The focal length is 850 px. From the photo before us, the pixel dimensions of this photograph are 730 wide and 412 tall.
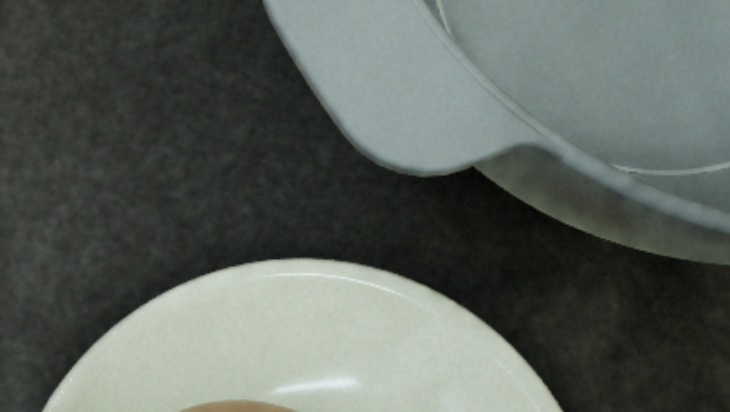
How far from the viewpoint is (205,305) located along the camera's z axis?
14.3cm

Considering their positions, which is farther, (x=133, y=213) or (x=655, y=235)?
(x=133, y=213)

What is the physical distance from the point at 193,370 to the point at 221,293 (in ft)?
0.047

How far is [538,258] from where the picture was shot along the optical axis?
0.530ft

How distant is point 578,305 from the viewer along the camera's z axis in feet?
0.526

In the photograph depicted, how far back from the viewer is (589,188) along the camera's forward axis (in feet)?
0.359

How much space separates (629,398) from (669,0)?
74mm

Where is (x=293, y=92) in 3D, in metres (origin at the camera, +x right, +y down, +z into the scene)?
(-0.014, -0.021, 0.164)

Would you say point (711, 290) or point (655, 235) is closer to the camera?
point (655, 235)

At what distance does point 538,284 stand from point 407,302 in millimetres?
28

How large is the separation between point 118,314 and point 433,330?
0.186 feet

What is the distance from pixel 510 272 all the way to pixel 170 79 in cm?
7.3

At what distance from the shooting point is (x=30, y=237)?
0.498ft

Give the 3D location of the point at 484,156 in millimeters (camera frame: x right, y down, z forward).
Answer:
(14, -6, 105)

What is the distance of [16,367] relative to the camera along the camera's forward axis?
0.146 meters

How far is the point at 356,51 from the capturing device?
0.107 meters

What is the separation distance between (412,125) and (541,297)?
66mm

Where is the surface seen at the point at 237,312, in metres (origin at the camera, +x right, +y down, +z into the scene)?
(-0.022, 0.019, 0.144)

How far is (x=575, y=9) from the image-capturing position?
16.7cm

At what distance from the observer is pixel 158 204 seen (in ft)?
0.511
